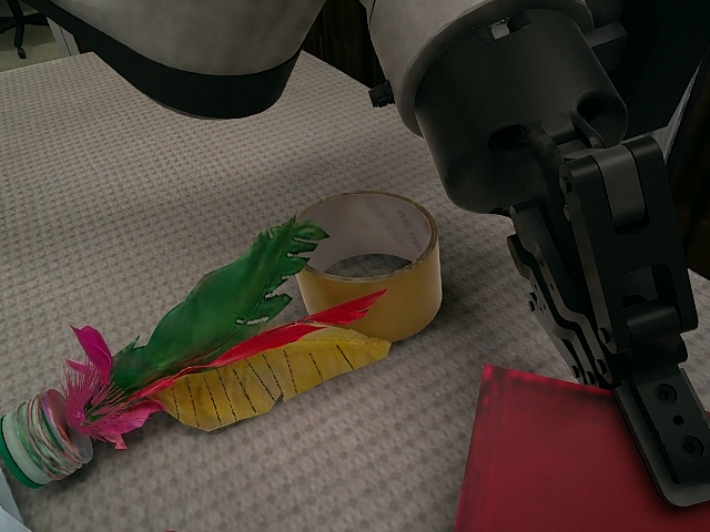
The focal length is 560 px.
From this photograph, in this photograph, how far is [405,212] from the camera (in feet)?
1.10

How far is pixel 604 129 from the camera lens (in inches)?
8.21

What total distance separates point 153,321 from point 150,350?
0.08 metres

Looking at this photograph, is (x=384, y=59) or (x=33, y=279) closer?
(x=384, y=59)

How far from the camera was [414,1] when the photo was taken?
22.2cm

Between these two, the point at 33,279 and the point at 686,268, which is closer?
the point at 686,268

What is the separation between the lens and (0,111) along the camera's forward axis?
0.60 meters

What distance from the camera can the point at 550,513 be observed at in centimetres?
17.6

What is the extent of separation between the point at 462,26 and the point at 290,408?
195mm

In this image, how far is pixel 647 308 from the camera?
0.16 m

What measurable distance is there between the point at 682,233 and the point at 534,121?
1.313 feet

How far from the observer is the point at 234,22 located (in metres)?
0.24

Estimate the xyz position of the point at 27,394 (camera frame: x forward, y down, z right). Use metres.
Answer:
(0.302, 0.070, -0.178)

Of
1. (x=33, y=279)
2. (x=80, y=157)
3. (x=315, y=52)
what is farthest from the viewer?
(x=315, y=52)

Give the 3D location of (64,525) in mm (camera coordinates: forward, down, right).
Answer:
(245, 115, -128)

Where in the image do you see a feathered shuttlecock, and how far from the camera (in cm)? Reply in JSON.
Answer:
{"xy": [50, 448], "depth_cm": 23.8}

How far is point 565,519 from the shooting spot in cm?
17.5

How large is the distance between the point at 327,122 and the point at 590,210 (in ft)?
1.33
